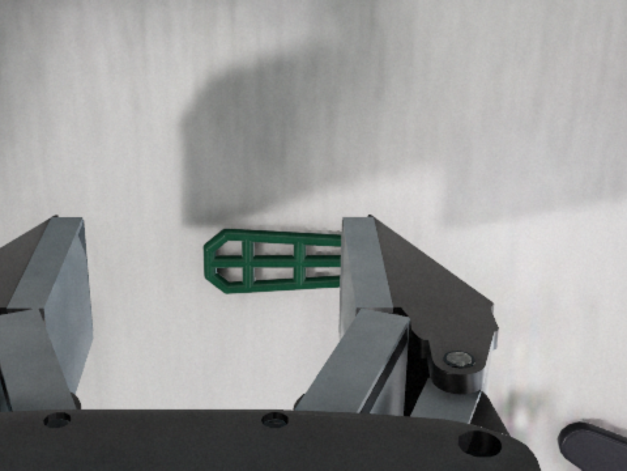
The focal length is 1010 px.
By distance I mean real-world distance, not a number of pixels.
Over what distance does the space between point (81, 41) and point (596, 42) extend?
11.0 cm

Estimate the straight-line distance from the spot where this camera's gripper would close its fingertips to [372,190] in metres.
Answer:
0.047

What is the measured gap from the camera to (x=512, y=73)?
220 mm

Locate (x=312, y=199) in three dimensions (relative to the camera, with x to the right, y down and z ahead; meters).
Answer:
(0.000, -0.008, 0.232)

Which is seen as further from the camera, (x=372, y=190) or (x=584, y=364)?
(x=584, y=364)

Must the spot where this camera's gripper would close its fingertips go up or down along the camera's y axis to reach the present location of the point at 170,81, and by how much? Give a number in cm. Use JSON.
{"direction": "up", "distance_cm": 4.1}

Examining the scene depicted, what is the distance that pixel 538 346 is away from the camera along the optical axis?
0.821 feet

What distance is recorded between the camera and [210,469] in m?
0.104

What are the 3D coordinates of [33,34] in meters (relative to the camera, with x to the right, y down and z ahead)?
(-0.060, -0.043, 0.213)

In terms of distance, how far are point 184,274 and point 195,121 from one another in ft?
0.126

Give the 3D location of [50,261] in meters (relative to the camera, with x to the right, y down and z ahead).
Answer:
(-0.046, 0.004, 0.176)

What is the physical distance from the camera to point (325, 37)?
0.216 m

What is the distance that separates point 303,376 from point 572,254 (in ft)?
0.234

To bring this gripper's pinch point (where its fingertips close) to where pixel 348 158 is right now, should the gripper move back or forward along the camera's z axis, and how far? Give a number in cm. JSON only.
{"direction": "forward", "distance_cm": 2.5}

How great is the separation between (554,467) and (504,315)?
0.160ft

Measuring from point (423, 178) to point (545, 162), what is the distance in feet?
0.090

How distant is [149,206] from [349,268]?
0.232 feet

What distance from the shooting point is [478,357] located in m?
0.151

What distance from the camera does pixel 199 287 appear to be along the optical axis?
9.46 inches

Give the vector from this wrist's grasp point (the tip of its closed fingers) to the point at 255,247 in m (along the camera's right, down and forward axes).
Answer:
(0.006, -0.005, 0.034)

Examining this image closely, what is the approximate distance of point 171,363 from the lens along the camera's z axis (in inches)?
9.81

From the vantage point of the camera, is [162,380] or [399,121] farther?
[162,380]

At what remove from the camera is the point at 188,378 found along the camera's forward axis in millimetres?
251

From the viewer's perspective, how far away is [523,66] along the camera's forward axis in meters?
0.220

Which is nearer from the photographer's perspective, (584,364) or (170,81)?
(170,81)
